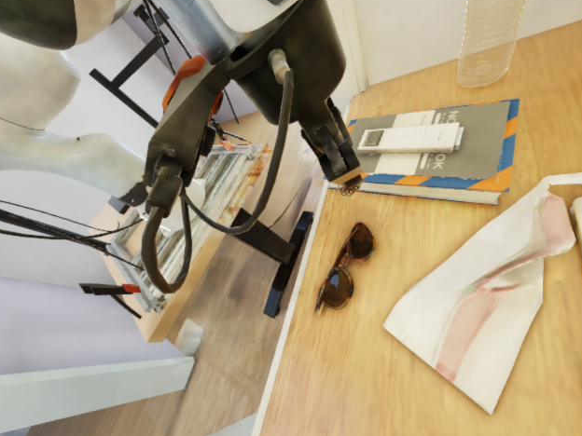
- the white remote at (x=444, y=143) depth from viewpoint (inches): 10.3
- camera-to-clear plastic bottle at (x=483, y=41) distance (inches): 11.0
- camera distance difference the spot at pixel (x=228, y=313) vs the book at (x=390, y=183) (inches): 37.5
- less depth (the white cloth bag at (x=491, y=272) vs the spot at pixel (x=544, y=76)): white cloth bag at (x=491, y=272)
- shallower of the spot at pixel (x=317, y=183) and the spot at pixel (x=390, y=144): spot at pixel (x=390, y=144)
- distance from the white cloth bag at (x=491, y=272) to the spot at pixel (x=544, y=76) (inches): 13.1
